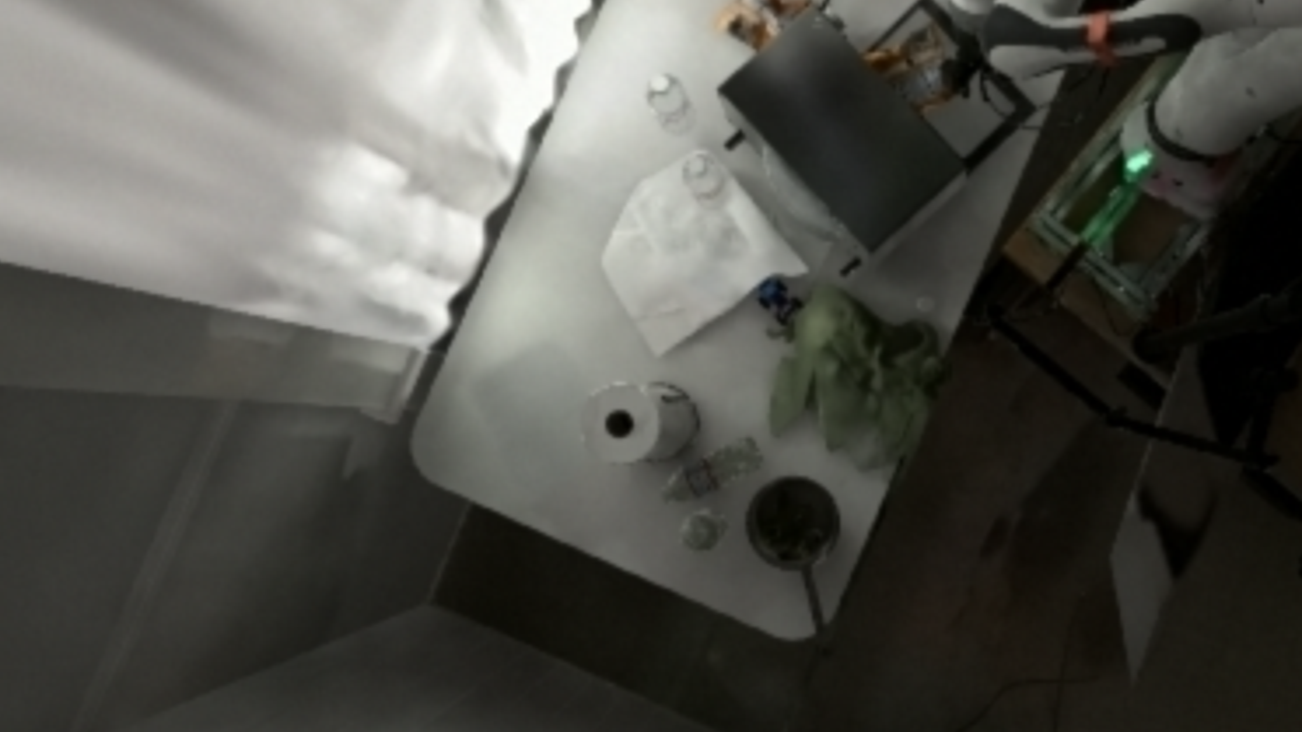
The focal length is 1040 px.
Not the length, the width: how wide is the paper towel roll at (600, 422)?
A. 0.4ft
B. 1.0ft
C. 0.2ft
D. 0.6ft
=> A. 0.4ft
Which one is farther, camera-wise: the saucepan at (799, 495) or the paper towel roll at (600, 422)?
A. the saucepan
B. the paper towel roll
=> A. the saucepan
